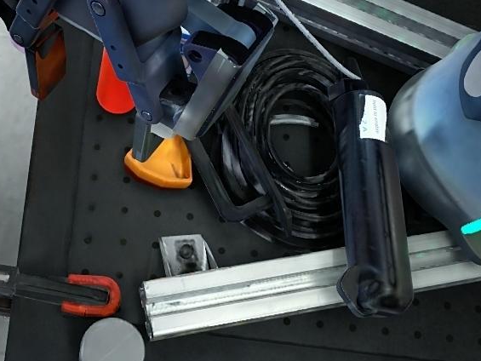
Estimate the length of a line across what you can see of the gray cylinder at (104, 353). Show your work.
True size ≈ 4.3 cm
Endpoints: (79, 353), (144, 353)
Apparent size = 144 - 79 = 65 px
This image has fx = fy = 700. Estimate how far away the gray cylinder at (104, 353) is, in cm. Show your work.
Depth = focal length · true size / apparent size = 700 · 4.3 / 65 = 46.3 cm
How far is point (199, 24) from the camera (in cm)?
25.4
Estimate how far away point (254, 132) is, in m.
0.56
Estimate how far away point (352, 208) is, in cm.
49.0
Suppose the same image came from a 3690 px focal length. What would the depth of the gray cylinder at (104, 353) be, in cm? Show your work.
Depth = focal length · true size / apparent size = 3690 · 4.3 / 65 = 244.1 cm
